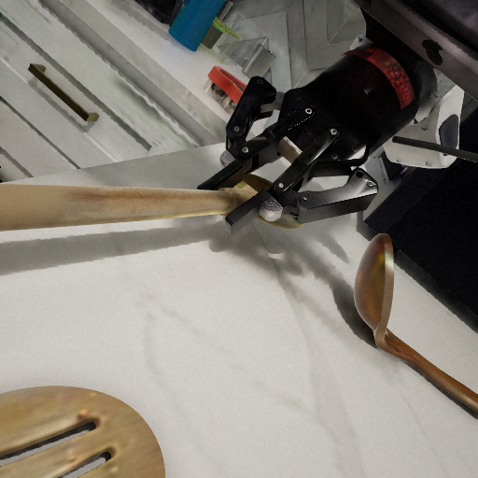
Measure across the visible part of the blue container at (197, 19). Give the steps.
True size: about 6.5 cm
Edges: (181, 9), (209, 26)
Size in pixels = sqrt((209 - 181)^2 + (26 - 9)^2) = 33 px
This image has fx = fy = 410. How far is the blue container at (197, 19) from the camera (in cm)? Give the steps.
Distance = focal length * true size / size in pixels = 410 * 6.5 / 33 = 80.8 cm
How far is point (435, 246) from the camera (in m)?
0.587
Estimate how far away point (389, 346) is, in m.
0.358
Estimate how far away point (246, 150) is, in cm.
29.5
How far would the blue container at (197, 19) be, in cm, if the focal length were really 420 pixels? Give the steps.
Distance = focal length * true size / size in pixels = 420 * 6.5 / 33 = 82.7 cm
